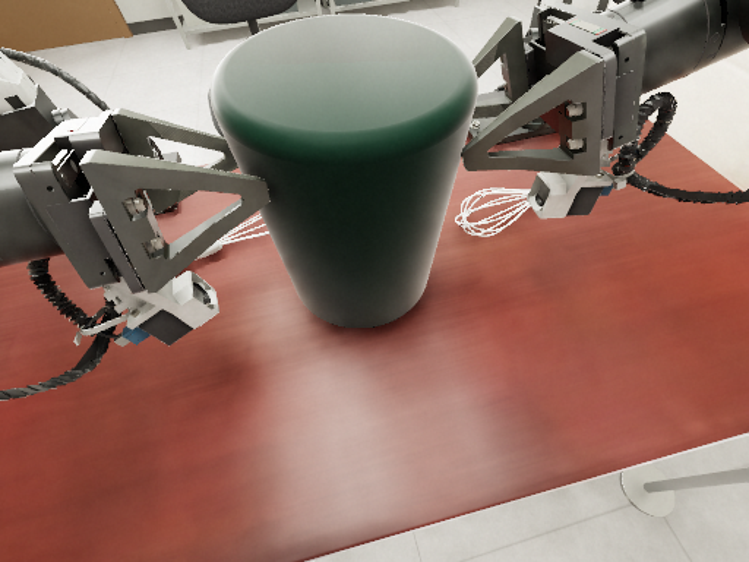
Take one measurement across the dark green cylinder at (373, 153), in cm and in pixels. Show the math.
Actual size ≈ 20.6 cm
Opposite edges: (310, 17), (429, 273)
Apparent size = sqrt((429 - 310)^2 + (273 - 17)^2) = 282 px
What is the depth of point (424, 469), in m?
0.276
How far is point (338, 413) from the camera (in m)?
0.303
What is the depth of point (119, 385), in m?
0.328
